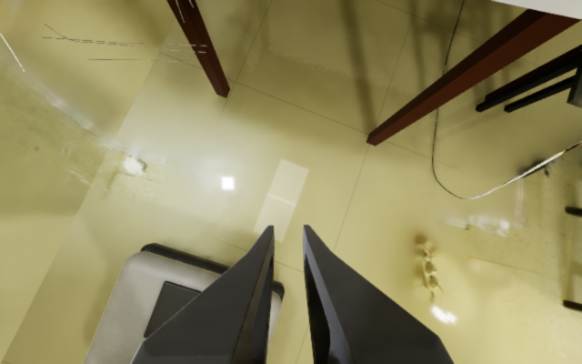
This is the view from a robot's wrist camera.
The estimated depth of the spot at (11, 167) from the camera is fifty-five centimetres.
In this image, the depth of the spot at (450, 332) is roughly eighty-two centimetres.
The spot at (311, 21) appears at a camera distance of ninety-three centimetres.
Comparing the spot at (398, 73) with the spot at (190, 349), the object at greater depth is the spot at (398, 73).
The spot at (298, 216) lies at roughly eighty-three centimetres from the camera.
